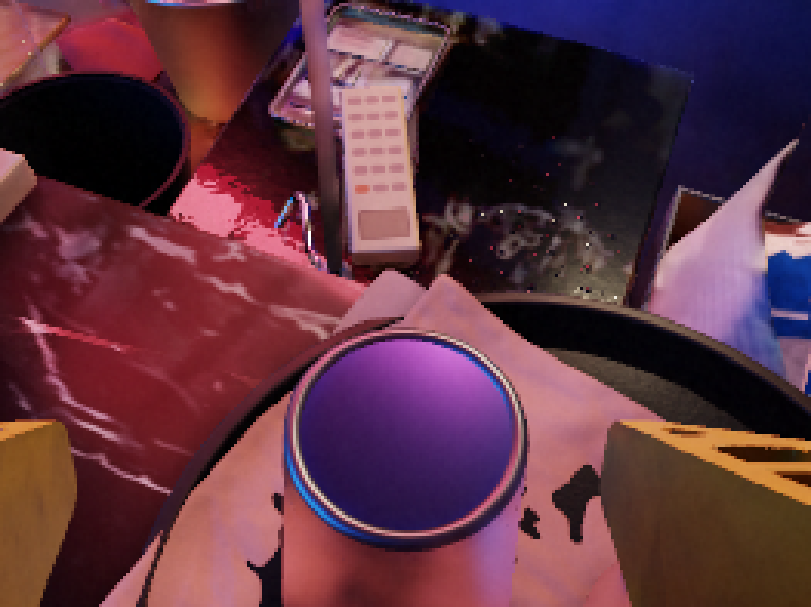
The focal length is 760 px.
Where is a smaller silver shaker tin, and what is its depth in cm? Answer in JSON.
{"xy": [439, 528], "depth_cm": 17.0}
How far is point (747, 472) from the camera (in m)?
0.078
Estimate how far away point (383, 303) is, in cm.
35.9
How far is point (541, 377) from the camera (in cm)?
34.8
